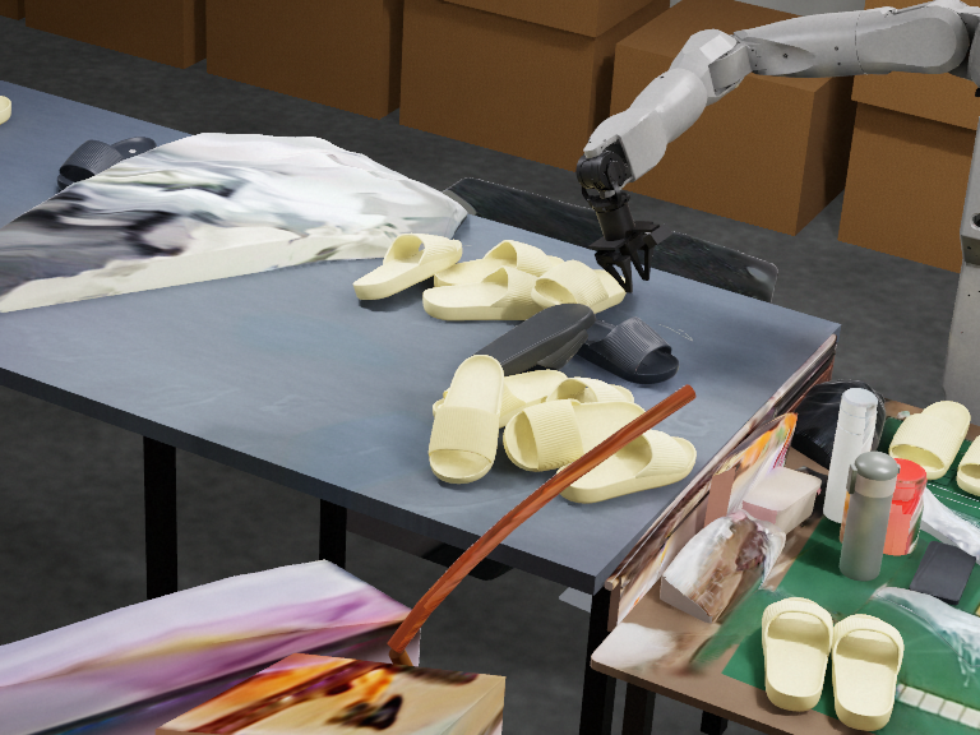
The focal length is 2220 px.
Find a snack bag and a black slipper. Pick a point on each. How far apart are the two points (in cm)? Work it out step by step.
Snack bag: at (761, 452), depth ~ 358.5 cm
Black slipper: at (650, 354), depth ~ 388.2 cm
Gap in the image plane ~ 22.5 cm
Depth gap = 388.2 - 358.5 = 29.7 cm
Distance = sqrt(gap in the image plane**2 + depth gap**2) = sqrt(22.5**2 + 29.7**2) = 37.3 cm
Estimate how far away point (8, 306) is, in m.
3.918
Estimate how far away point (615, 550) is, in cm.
336.6
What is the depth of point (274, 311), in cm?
397.8
